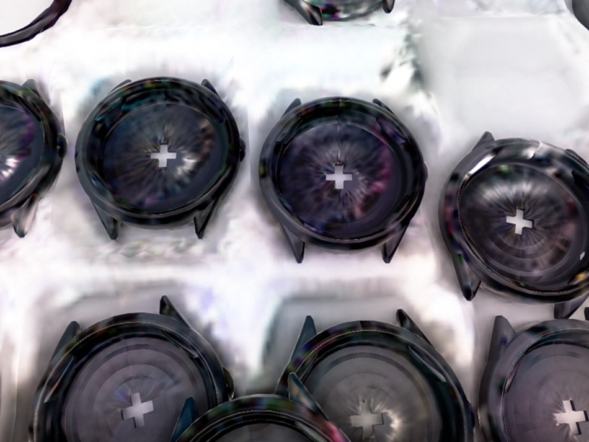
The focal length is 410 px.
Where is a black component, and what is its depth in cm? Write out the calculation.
Pixel: (127, 176)
Opposite edges: (74, 159), (245, 156)
Span in the image = sqrt((245 - 74)^2 + (159 - 156)^2) = 171 px
Real span ≈ 4.7 cm
Distance = focal length * real span / span in the image = 410 * 4.7 / 171 = 11.3 cm
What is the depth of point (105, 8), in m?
0.137
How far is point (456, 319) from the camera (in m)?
0.102
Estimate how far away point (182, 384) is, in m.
0.104
